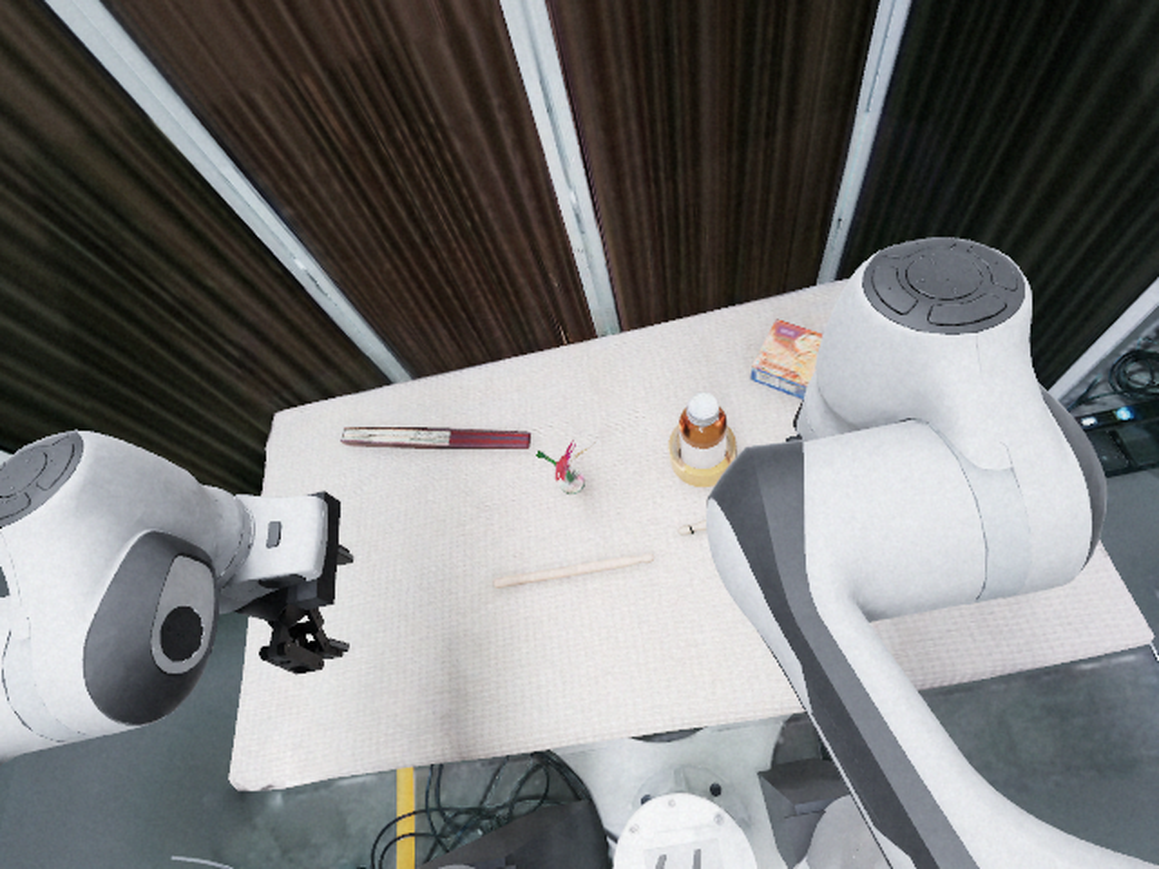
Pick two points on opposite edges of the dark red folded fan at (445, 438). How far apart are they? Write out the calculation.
Real size ≈ 32.1 cm
Edges: (342, 438), (530, 438)
Size in the image = 530 - 342 = 188 px
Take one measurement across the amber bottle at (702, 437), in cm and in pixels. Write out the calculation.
Real size ≈ 6.1 cm
Edges: (679, 437), (726, 437)
Size in the image = 726 - 679 = 47 px
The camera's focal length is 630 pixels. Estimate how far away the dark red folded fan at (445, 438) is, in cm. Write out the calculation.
Depth = focal length · real size / size in the image = 630 · 32.1 / 188 = 107.6 cm
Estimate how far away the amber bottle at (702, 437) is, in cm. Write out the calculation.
Depth = focal length · real size / size in the image = 630 · 6.1 / 47 = 81.8 cm
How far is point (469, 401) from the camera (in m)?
1.067
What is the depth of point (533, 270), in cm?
110.0
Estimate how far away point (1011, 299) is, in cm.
28.1
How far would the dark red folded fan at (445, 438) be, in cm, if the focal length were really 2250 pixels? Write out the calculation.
Depth = focal length · real size / size in the image = 2250 · 32.1 / 188 = 384.2 cm
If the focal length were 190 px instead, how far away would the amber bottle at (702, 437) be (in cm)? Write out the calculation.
Depth = focal length · real size / size in the image = 190 · 6.1 / 47 = 24.7 cm
